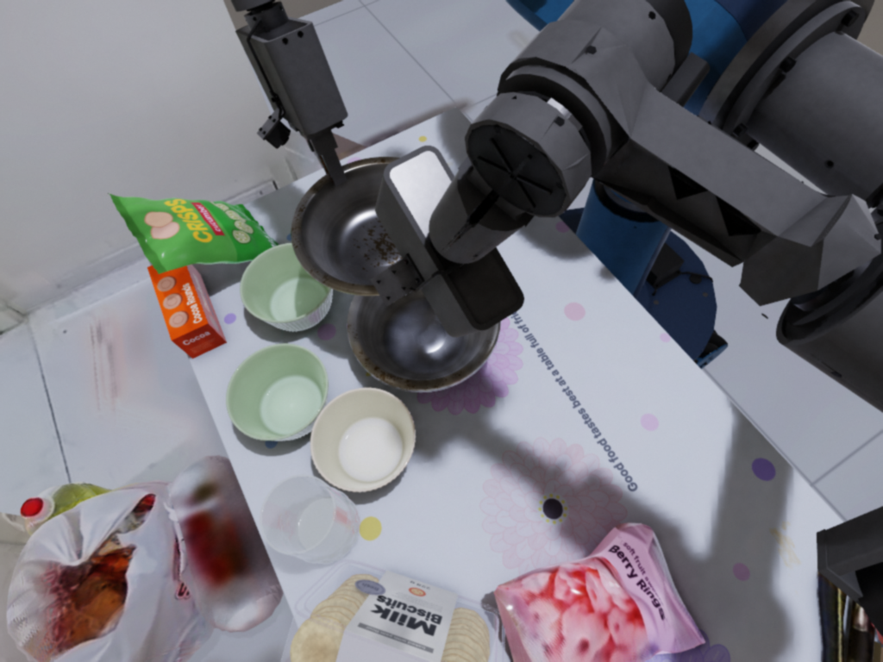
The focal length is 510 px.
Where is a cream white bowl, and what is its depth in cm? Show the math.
Pixel: (353, 455)
Edges: (310, 440), (415, 440)
Size in the image = 415 - 310 = 105 px
Real size ≈ 11.5 cm
Distance from the camera = focal length * real size / size in the image = 510 * 11.5 / 105 = 55.9 cm
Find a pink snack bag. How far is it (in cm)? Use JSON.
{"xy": [571, 596], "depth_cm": 45.6}
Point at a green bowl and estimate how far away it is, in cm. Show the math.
Pixel: (281, 395)
Edges: (227, 391), (328, 391)
Size in the image = 328 - 227 = 101 px
Real size ≈ 11.8 cm
Distance from the camera = focal length * real size / size in the image = 510 * 11.8 / 101 = 59.6 cm
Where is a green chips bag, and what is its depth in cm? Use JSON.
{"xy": [159, 234], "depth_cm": 61.8}
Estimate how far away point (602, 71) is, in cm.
20.6
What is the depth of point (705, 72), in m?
0.240
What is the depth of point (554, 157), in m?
0.205
